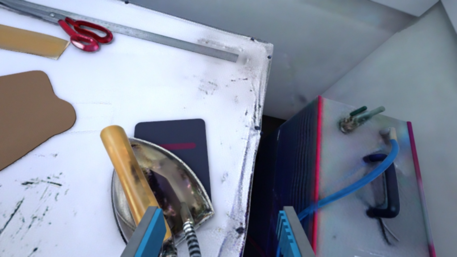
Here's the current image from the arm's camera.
how far in front of the tool tip is the long metal ruler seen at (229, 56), along the approach
Answer: 0.417 meters.
how far in front of the tool tip is the blue hose seen at (338, 195), along the approach
Answer: 0.160 meters.
how far in front of the tool tip is the point at (301, 121), along the approach
Answer: 0.375 meters.
how far in front of the tool tip is the point at (323, 124), along the approach
Answer: 0.300 meters.
